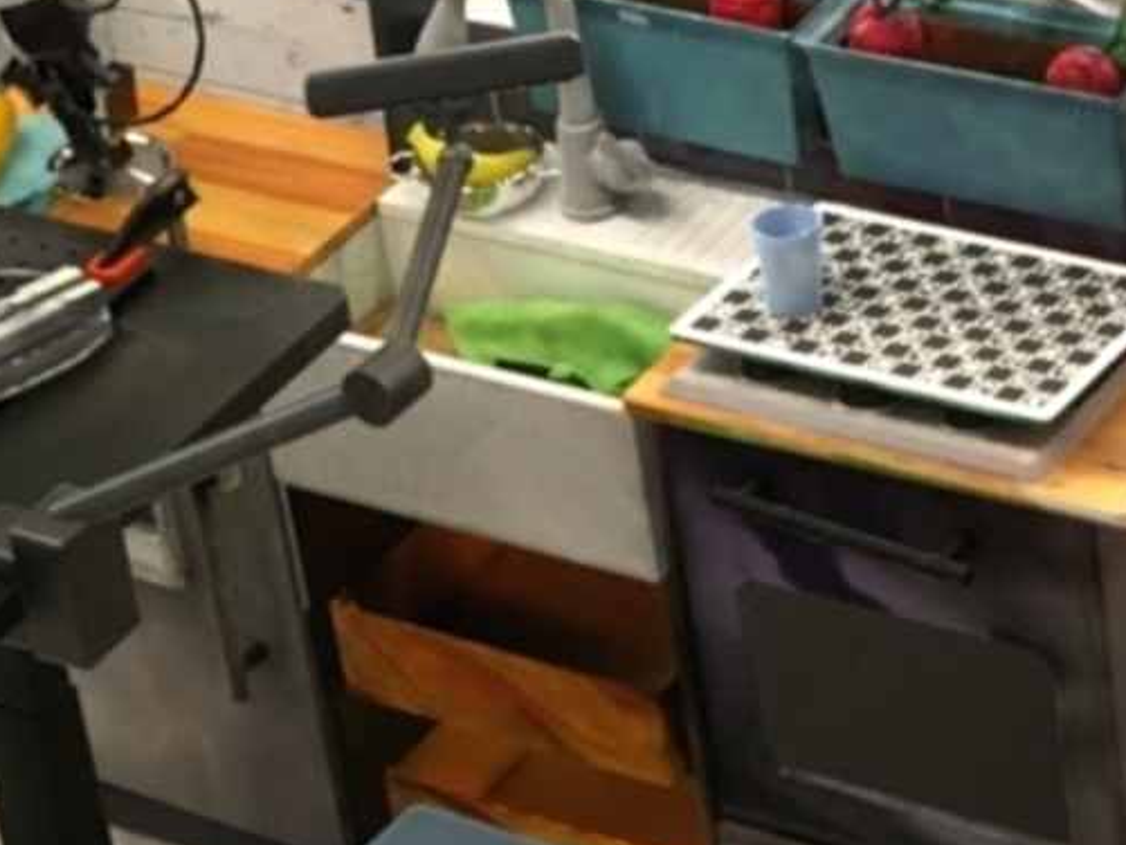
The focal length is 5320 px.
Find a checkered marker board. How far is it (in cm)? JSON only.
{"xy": [1068, 311], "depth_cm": 360.8}
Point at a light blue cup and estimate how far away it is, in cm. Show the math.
Location: (801, 237)
Opposite edges: (786, 204), (786, 319)
Size in the image = 319 - 204 = 115 px
Real size ≈ 7.9 cm
Depth = focal length · real size / size in the image = 5320 · 7.9 / 115 = 365.5 cm
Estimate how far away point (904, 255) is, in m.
3.706
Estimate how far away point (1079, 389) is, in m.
3.515
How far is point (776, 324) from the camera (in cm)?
364.3
